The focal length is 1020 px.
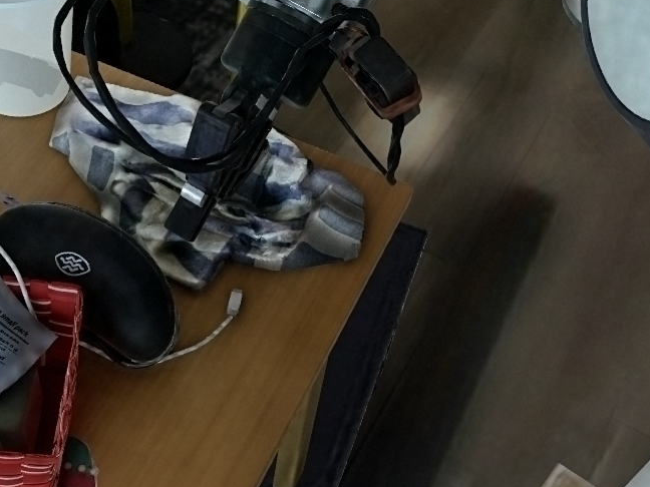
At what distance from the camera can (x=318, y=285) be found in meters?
0.820

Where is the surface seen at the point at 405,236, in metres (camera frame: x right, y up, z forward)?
(0.124, 0.010, 1.583)

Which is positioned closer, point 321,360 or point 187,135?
point 321,360

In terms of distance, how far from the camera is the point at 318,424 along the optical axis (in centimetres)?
135.3

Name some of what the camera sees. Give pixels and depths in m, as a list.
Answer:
- translucent plastic bin (12, 39): 0.820 m

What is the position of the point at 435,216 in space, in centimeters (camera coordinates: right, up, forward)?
(23.2, 5.6, 216.5)

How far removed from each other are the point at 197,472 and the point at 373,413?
1158 millimetres

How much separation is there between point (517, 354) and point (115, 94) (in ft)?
4.029

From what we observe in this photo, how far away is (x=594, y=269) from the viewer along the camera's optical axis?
2.127 m

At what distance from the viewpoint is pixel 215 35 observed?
8.034 ft

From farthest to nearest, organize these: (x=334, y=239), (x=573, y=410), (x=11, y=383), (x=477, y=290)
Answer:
(x=477, y=290) > (x=573, y=410) > (x=334, y=239) > (x=11, y=383)

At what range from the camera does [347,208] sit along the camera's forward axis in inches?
33.75

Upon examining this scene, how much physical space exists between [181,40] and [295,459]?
143.9cm

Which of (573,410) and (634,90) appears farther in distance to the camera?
(573,410)

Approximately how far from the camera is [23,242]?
70.8cm

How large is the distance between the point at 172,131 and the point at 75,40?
1.160 metres

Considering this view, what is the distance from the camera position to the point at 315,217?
0.840 m

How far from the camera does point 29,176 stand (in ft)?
2.801
